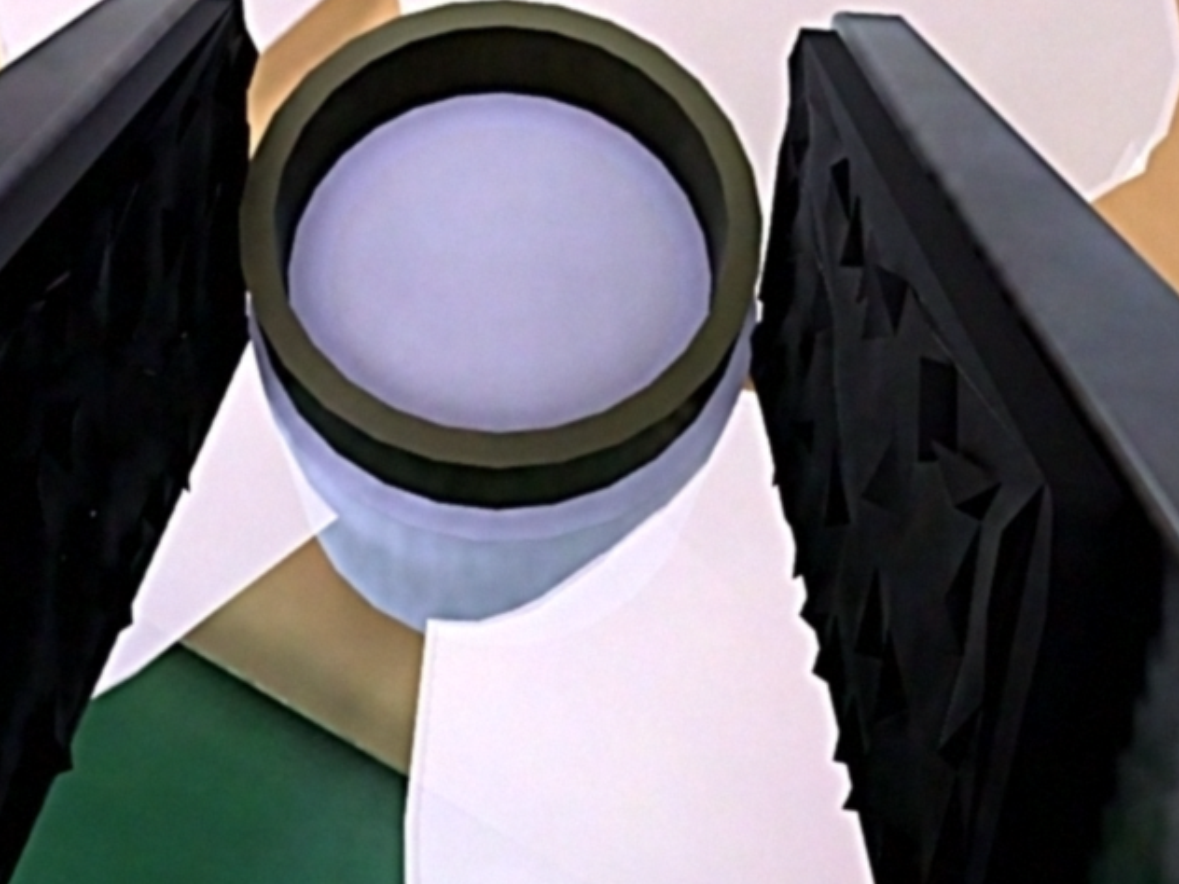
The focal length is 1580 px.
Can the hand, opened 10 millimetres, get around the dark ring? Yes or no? no
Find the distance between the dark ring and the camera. 81 millimetres
